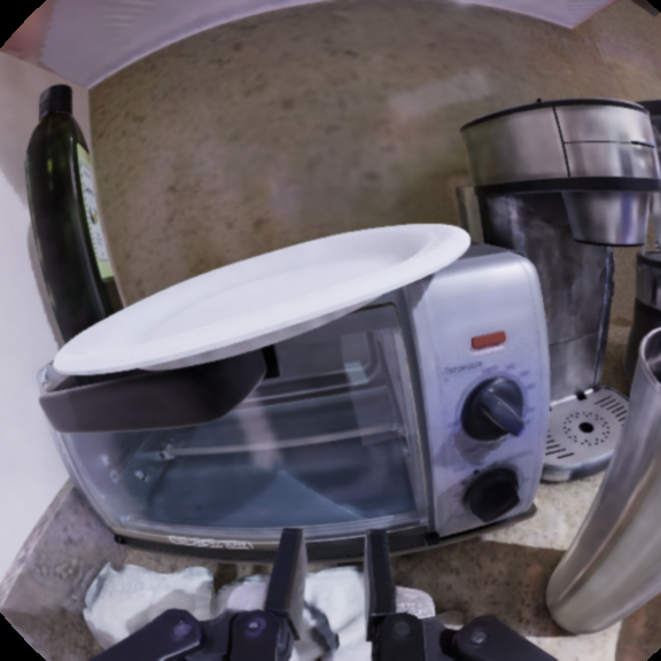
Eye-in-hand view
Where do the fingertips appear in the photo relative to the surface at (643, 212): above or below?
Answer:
below
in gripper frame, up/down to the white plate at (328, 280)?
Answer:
up 94 millimetres
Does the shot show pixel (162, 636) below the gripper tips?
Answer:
yes
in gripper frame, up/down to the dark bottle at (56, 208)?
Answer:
up 168 millimetres
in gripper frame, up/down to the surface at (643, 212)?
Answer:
up 154 millimetres
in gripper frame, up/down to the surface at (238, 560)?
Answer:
down 122 millimetres
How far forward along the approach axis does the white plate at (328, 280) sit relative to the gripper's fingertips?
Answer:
86 millimetres
